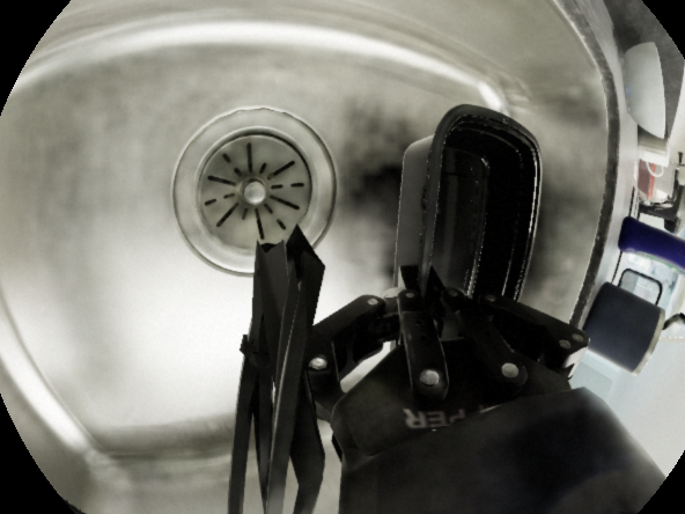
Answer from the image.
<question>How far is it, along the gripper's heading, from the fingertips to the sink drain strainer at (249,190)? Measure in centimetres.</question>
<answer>Around 1.5 cm</answer>
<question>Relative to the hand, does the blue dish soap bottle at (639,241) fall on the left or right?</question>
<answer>Right</answer>
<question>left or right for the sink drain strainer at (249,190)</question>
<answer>Left</answer>
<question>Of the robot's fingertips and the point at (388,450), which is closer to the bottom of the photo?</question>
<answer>The point at (388,450)</answer>
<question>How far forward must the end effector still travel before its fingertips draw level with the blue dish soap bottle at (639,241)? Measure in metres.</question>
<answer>Around 0.069 m</answer>
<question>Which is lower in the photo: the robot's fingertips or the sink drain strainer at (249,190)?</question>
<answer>The robot's fingertips</answer>
